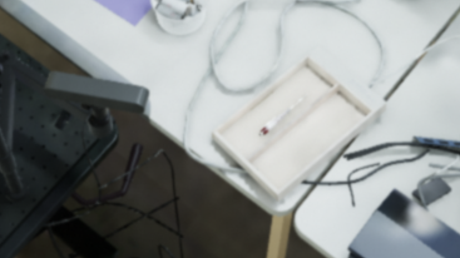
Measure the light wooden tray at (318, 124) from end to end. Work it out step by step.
Real size: about 28.6 cm
Opposite edges: (243, 168), (353, 74)
Size in the image = sqrt((353 - 243)^2 + (168 - 74)^2) = 145 px
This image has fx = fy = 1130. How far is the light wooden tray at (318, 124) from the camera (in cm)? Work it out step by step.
Depth = focal length * real size / size in the image = 1130 * 28.6 / 145 = 222.9 cm
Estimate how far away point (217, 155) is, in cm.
213.9
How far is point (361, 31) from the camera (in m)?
2.26
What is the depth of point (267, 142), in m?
2.11
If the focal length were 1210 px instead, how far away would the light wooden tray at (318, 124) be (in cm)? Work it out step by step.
Depth = focal length * real size / size in the image = 1210 * 28.6 / 145 = 238.7 cm
